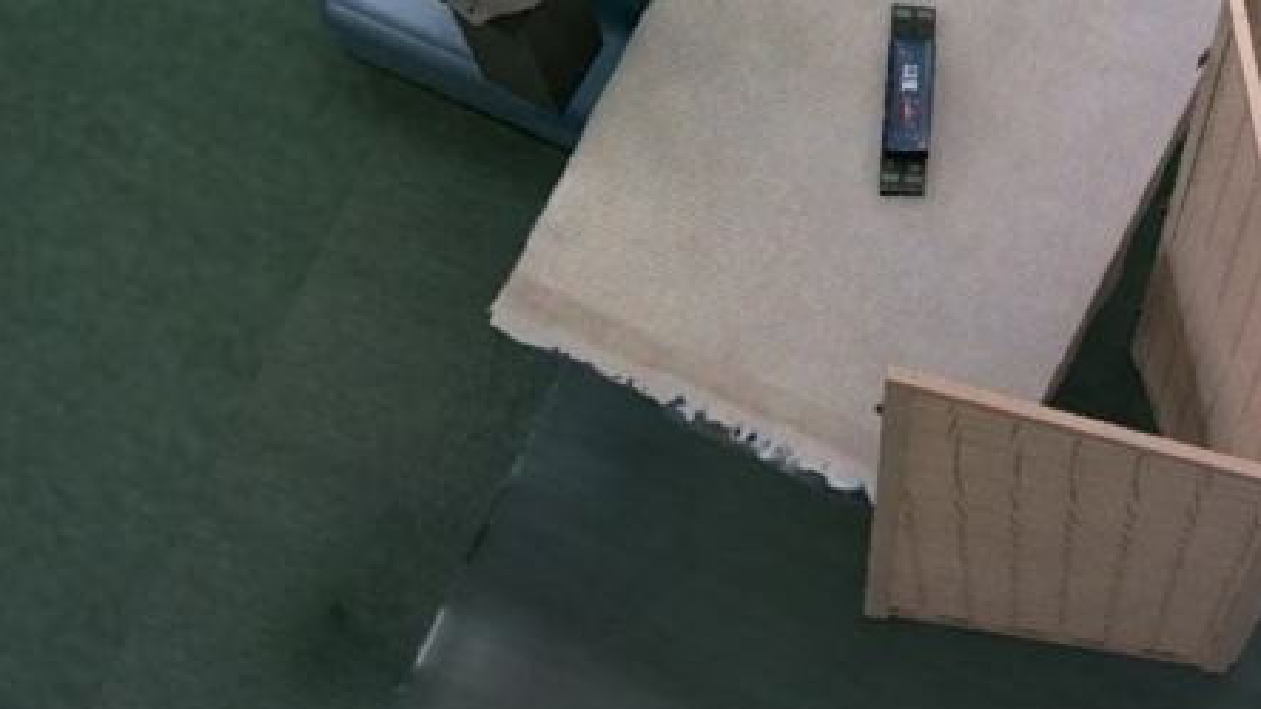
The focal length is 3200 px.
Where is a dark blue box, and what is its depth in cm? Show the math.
Location: (906, 58)
Endpoints: (905, 156), (914, 40)
Apparent size = sqrt((914 - 905)^2 + (156 - 40)^2) = 116 px
True size ≈ 16.6 cm
Distance = focal length * true size / apparent size = 3200 * 16.6 / 116 = 457.9 cm
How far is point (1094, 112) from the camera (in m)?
4.404
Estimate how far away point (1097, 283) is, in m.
4.336
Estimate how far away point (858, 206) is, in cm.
441.8
